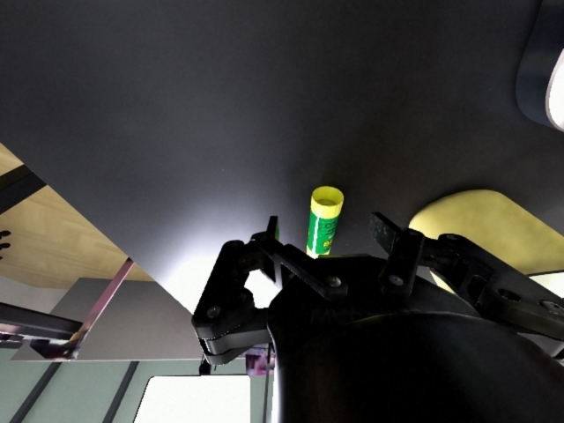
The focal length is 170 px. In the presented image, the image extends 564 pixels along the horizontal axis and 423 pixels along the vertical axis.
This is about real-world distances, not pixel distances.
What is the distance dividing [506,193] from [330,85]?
0.214 metres

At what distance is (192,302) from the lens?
20.06 inches

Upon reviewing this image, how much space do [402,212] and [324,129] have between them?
0.461 ft

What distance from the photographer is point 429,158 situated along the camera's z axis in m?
0.143

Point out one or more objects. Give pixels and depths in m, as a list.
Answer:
- glue stick (320, 238): 0.184 m

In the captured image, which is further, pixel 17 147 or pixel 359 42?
pixel 17 147

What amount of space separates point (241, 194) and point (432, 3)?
0.570 ft

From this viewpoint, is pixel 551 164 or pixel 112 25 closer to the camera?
pixel 112 25

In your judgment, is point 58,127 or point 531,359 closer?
point 531,359

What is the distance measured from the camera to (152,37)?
9.4 cm

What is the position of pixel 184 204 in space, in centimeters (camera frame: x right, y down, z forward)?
(-11.3, -0.8, 19.3)

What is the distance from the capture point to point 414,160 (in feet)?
0.476

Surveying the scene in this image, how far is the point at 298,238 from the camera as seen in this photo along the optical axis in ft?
0.780

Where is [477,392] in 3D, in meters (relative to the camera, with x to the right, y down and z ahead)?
(0.029, 0.027, 0.025)

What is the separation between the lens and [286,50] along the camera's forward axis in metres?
0.096

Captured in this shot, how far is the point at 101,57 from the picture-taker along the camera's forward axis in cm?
10.1

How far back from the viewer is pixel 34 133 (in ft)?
0.447
